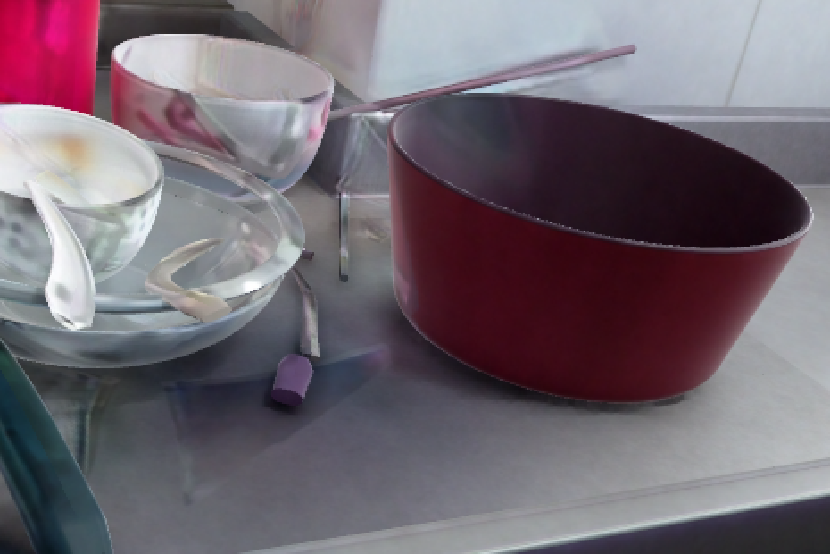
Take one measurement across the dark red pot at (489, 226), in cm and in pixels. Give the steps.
True size: about 17.6 cm
Edge pixels: (389, 203), (765, 297)
Size in pixels = sqrt((765 - 389)^2 + (297 - 203)^2) = 388 px
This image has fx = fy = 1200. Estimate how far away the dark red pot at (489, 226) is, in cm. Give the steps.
Distance from the camera = focal length * true size / size in pixels = 1200 * 17.6 / 388 = 54.4 cm
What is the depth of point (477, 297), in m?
0.546
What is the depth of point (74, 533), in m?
0.395
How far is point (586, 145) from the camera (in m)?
0.688
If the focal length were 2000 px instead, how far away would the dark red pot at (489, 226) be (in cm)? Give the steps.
Distance from the camera = focal length * true size / size in pixels = 2000 * 17.6 / 388 = 90.7 cm
